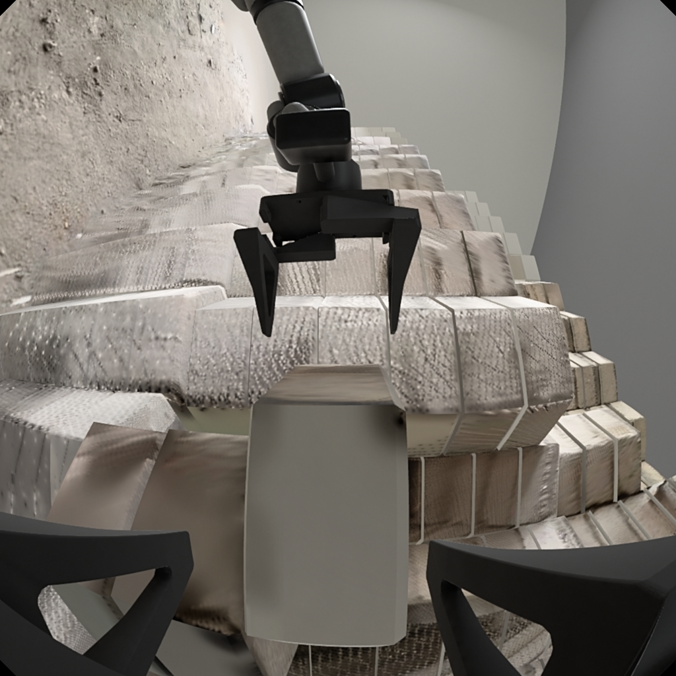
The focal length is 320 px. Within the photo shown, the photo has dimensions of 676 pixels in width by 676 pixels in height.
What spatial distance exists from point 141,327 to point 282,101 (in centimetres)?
29.5

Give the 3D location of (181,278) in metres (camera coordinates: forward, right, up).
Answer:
(0.457, -0.244, 0.092)

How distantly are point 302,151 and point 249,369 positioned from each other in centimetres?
23.4

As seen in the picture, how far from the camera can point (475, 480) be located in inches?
14.59

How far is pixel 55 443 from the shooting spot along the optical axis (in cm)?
19.8

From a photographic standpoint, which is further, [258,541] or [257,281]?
[257,281]

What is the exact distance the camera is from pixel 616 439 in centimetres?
38.8

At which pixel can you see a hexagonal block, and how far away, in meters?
[336,434], 0.138 meters

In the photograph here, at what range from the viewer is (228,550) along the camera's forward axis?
125mm

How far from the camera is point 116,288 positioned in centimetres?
46.0

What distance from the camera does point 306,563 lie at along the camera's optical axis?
11.3 centimetres

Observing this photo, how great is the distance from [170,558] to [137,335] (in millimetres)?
332

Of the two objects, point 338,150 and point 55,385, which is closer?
point 338,150

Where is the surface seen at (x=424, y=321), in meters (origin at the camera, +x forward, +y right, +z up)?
(0.338, 0.093, 0.018)

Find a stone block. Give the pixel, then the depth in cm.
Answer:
[495, 408], 30.6 cm

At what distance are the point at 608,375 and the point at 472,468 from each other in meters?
0.663

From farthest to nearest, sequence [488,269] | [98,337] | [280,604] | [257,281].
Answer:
[488,269] > [98,337] > [257,281] > [280,604]

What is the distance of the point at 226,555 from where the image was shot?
4.85 inches

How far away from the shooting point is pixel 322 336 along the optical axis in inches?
13.41
